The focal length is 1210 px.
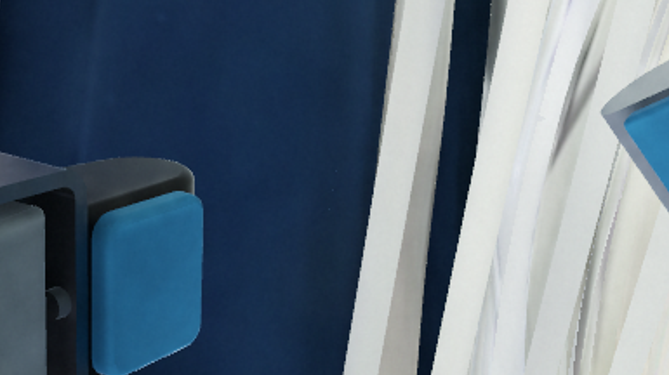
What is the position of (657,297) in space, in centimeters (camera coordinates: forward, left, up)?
(37.1, -10.0, -3.4)

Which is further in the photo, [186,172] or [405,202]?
[405,202]

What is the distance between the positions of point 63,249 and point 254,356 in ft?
0.951

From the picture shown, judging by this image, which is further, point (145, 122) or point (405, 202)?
point (145, 122)

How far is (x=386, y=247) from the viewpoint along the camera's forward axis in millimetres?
373

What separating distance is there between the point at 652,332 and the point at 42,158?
8.36 inches

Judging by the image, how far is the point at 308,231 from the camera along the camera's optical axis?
42.0cm

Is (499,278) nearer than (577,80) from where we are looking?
No

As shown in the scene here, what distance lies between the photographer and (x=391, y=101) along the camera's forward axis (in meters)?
0.353

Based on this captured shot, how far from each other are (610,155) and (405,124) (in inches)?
2.36

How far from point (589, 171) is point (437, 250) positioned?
8.5cm

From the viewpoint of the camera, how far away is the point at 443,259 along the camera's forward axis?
16.48 inches

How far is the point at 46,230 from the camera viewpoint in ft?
0.488

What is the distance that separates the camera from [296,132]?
1.352 ft

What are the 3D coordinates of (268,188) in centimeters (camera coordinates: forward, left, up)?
(41.7, 2.3, 0.0)

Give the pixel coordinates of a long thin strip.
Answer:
(652, 301)

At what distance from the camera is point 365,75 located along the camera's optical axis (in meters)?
0.405

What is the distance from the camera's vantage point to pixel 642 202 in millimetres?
384
